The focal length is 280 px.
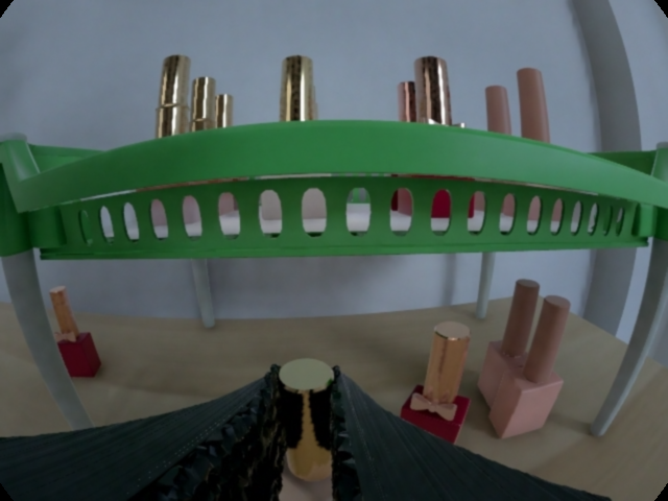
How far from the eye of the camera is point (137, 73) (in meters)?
0.214

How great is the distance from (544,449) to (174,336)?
1.020 ft

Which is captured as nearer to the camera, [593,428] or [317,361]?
[317,361]

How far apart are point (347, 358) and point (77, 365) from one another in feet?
0.752

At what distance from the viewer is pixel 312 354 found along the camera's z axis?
0.729 feet

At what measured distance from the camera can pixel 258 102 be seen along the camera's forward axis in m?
0.241

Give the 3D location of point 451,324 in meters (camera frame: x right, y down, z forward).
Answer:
(0.051, 0.032, 0.112)

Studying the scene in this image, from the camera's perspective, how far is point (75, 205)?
0.209 feet

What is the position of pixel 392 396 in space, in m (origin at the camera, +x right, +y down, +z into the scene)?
(0.040, 0.098, 0.168)

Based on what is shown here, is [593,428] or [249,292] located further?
[249,292]

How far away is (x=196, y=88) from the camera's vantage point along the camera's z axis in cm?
13.0

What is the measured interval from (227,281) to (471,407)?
248 millimetres

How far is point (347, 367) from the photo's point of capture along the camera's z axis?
20.3 centimetres

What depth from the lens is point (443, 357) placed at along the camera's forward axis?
4.09 inches

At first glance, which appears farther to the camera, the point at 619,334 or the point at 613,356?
the point at 619,334

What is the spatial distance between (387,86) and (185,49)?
0.222m

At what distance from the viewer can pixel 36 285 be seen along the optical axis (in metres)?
0.066
